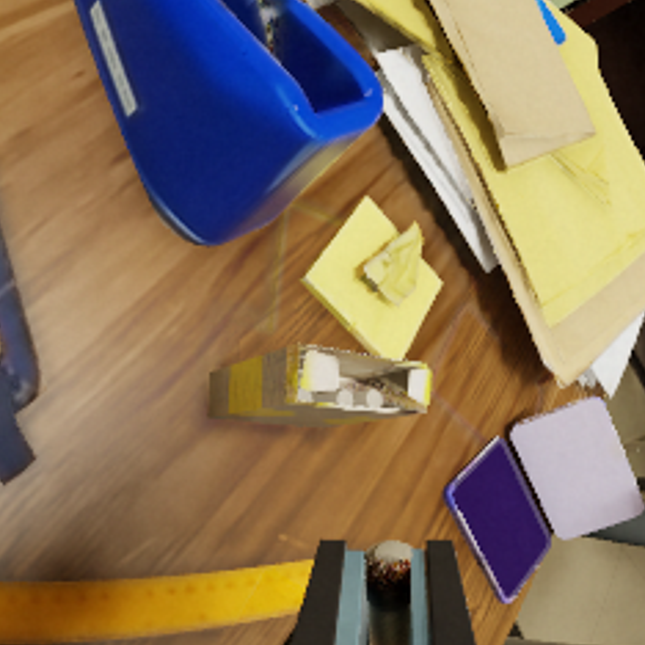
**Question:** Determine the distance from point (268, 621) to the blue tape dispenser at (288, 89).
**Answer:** ~239 mm

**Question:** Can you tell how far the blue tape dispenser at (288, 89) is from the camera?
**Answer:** ~215 mm

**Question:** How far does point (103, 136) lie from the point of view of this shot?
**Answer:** ~275 mm

